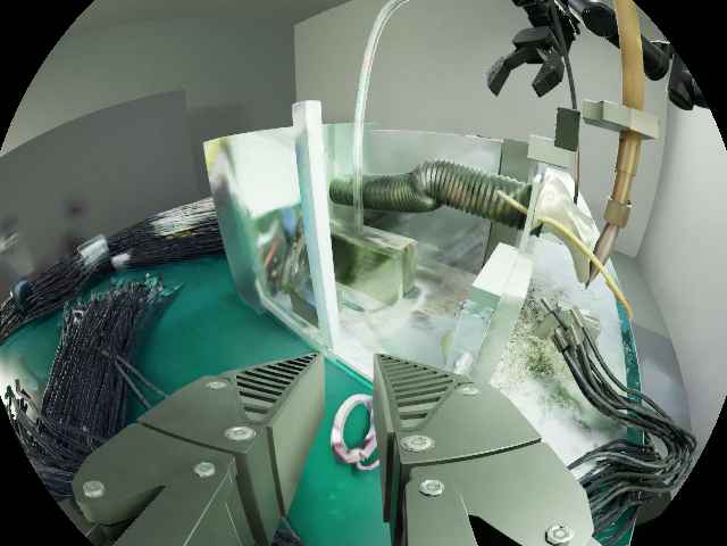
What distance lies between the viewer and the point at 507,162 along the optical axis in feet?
0.716

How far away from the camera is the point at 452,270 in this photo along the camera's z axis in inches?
12.23

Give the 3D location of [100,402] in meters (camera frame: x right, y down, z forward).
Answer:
(-0.208, 0.102, 0.116)

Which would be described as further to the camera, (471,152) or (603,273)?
(471,152)

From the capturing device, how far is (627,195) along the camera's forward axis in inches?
4.22

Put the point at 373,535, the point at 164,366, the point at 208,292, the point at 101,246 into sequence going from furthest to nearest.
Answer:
the point at 101,246 > the point at 208,292 > the point at 164,366 > the point at 373,535

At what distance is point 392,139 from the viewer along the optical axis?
11.46 inches

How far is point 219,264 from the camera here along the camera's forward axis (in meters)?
0.364

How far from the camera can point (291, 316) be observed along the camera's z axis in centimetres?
24.1

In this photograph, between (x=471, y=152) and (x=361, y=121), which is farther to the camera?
(x=471, y=152)

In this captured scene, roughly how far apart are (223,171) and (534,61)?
53.7 cm

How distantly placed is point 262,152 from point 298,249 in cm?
9.5

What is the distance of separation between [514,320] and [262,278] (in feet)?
0.743

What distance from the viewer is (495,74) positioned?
0.329 meters

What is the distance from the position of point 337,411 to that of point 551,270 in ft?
1.079

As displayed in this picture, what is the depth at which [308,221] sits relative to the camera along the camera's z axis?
6.10 inches

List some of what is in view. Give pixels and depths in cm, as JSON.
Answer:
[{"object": "key ring", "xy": [342, 454], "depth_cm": 13.8}, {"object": "curved light grey tube", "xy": [379, 21], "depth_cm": 15.2}, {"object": "thin yellow tube", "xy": [612, 284], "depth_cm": 11.9}, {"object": "soldering iron station", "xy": [631, 156], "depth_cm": 9.4}]

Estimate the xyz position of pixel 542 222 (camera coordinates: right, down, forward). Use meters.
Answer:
(0.122, -0.035, 0.150)
